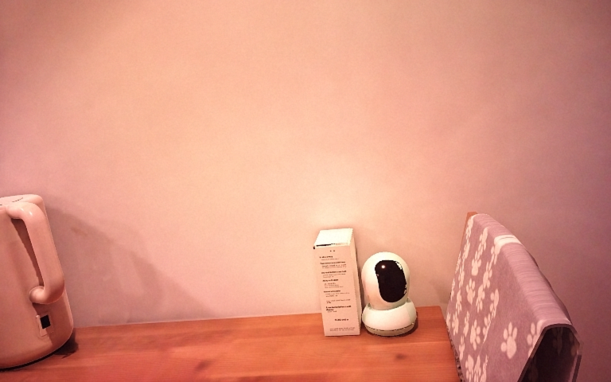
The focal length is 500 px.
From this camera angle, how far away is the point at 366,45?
29.46 inches

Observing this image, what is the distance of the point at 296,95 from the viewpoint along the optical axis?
777 mm

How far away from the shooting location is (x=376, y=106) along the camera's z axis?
76.5 centimetres

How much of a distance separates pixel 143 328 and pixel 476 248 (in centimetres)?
58.4

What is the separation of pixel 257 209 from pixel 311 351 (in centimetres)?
24.3

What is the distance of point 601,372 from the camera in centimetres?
80.8

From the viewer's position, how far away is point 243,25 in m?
0.77

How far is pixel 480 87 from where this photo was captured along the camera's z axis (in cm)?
74.0

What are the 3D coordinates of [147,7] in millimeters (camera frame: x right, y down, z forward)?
(-247, -287, 778)

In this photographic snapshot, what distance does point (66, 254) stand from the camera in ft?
2.91

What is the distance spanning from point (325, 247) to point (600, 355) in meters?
0.49

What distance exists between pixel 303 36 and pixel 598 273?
58.8cm

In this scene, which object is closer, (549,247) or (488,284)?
(488,284)

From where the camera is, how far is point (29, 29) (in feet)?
2.65

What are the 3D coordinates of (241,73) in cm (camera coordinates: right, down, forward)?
(-10.1, -18.4, 78.1)

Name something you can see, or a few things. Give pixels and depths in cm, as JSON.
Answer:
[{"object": "white printed carton", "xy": [340, 242], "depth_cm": 72.8}]

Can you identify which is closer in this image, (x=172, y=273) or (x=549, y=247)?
(x=549, y=247)

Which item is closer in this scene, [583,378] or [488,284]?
[488,284]
